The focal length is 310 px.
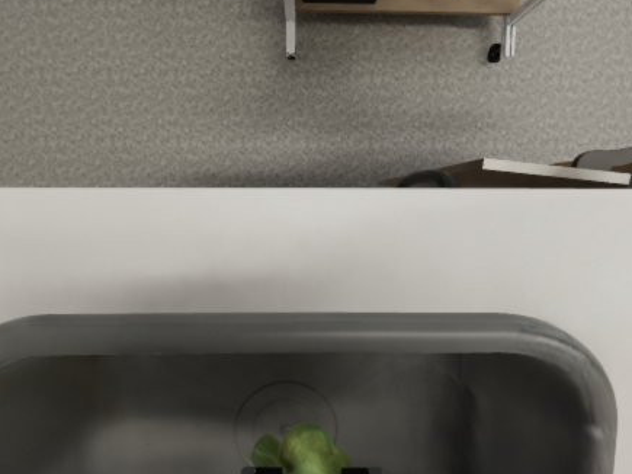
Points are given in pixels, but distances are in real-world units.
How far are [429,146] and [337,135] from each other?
235mm

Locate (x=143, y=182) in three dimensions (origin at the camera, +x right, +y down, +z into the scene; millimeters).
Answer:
(-433, -142, 755)

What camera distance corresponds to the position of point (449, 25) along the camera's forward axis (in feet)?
2.411

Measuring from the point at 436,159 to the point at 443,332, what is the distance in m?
0.760

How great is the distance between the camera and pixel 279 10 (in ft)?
2.342

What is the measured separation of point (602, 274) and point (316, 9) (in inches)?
29.08

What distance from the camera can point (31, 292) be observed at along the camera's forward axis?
0.104 m

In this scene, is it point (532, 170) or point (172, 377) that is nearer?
point (172, 377)

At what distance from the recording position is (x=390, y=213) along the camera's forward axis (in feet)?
0.347

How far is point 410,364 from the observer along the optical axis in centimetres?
18.1

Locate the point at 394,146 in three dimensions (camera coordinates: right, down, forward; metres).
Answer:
(0.198, -0.237, 0.769)

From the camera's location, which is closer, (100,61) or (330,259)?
(330,259)

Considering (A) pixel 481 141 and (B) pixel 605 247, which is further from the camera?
(A) pixel 481 141

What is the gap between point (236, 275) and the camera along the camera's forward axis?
0.106 m

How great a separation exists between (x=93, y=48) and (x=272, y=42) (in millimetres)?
429

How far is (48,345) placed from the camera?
0.100 metres

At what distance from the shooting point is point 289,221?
105 millimetres
